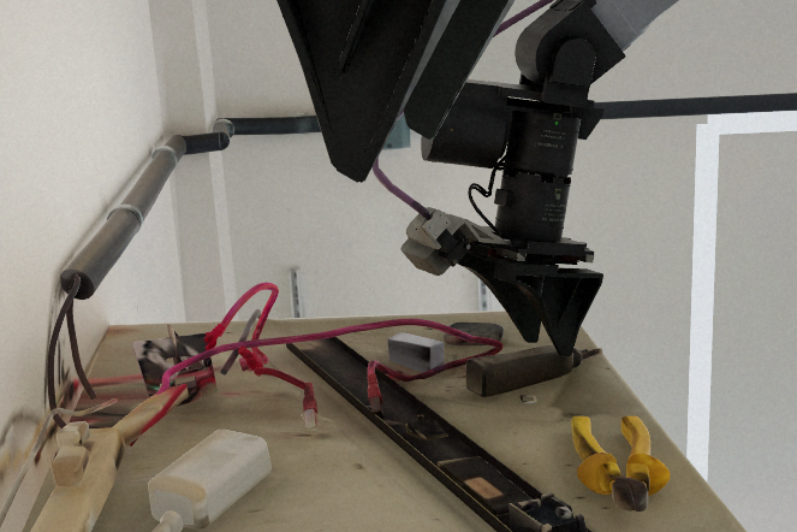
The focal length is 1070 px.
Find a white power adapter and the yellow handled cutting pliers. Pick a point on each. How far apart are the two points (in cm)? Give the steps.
White power adapter: pixel (210, 463), depth: about 73.5 cm
Yellow handled cutting pliers: pixel (652, 474), depth: about 72.4 cm
Offset across the image: about 30.0 cm
Depth offset = 73.5 - 72.4 = 1.1 cm
Total distance = sqrt(offset across the image^2 + depth offset^2) = sqrt(30.0^2 + 1.1^2) = 30.0 cm
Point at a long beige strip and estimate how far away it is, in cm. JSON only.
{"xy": [84, 459], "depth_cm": 73.7}
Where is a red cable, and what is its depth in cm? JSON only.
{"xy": [376, 401], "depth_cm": 86.3}
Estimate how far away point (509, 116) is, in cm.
88.5
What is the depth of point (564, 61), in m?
0.846
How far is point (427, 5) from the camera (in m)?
0.332
